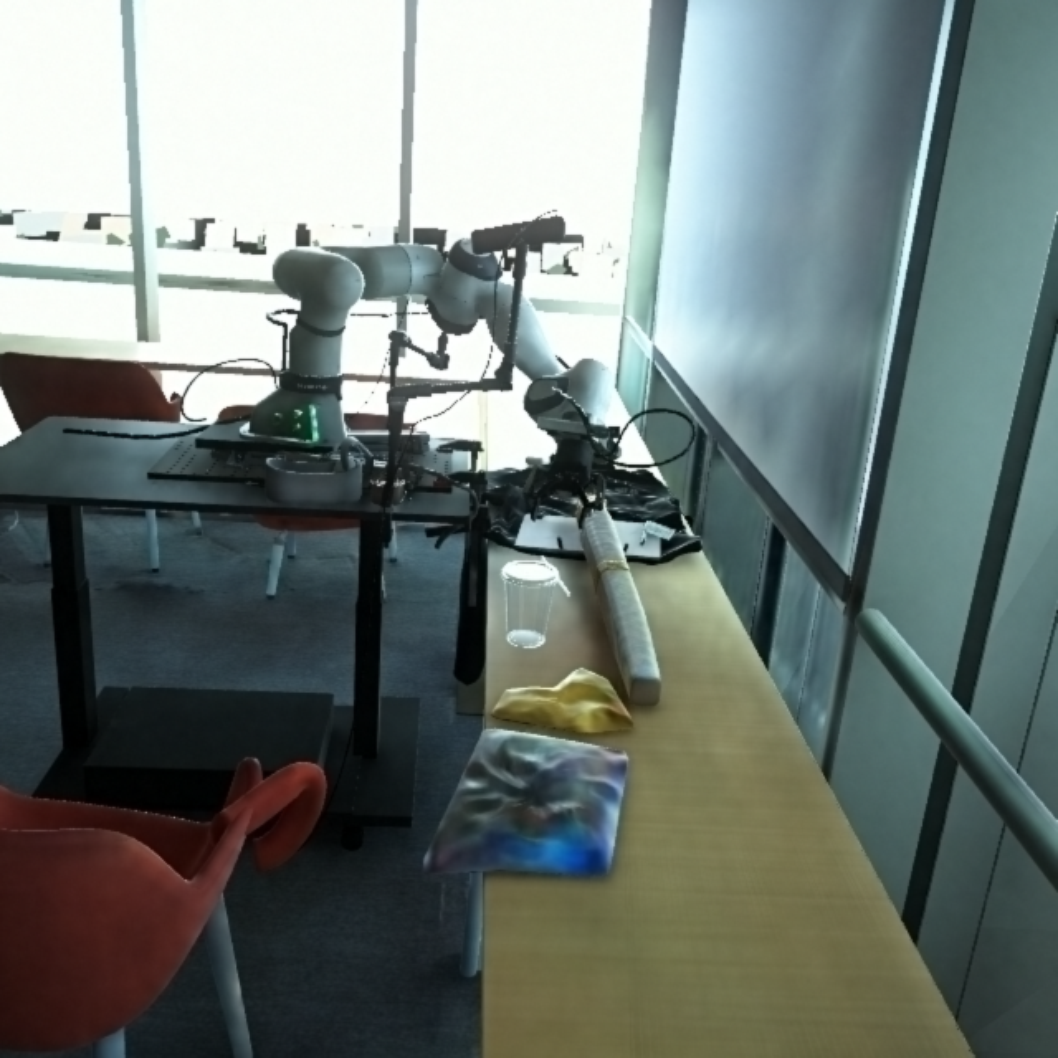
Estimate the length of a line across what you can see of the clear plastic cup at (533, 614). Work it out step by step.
Actual size: about 6.9 cm
Endpoints: (506, 613), (548, 616)
Apparent size = sqrt((548 - 506)^2 + (616 - 613)^2) = 42 px
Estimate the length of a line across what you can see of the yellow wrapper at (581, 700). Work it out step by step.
Actual size: about 16.9 cm
Endpoints: (511, 689), (624, 707)
Apparent size = sqrt((624 - 511)^2 + (707 - 689)^2) = 114 px
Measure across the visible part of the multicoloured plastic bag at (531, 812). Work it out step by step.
Actual size: about 20.3 cm
Endpoints: (451, 799), (616, 827)
Apparent size = sqrt((616 - 451)^2 + (827 - 799)^2) = 167 px
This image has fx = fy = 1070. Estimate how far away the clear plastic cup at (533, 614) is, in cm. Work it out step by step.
Depth = focal length * actual size / apparent size = 1070 * 6.9 / 42 = 175.8 cm
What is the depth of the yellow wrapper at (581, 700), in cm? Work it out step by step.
Depth = focal length * actual size / apparent size = 1070 * 16.9 / 114 = 158.6 cm
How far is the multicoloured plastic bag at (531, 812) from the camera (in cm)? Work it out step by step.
Depth = focal length * actual size / apparent size = 1070 * 20.3 / 167 = 130.1 cm
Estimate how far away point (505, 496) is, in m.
2.44
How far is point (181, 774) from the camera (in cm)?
225.7
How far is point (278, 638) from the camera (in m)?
3.32
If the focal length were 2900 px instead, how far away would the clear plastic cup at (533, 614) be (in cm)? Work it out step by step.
Depth = focal length * actual size / apparent size = 2900 * 6.9 / 42 = 476.4 cm
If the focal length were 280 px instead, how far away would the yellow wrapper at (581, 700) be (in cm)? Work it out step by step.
Depth = focal length * actual size / apparent size = 280 * 16.9 / 114 = 41.5 cm
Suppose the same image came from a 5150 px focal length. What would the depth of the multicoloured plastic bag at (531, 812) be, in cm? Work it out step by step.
Depth = focal length * actual size / apparent size = 5150 * 20.3 / 167 = 626.0 cm
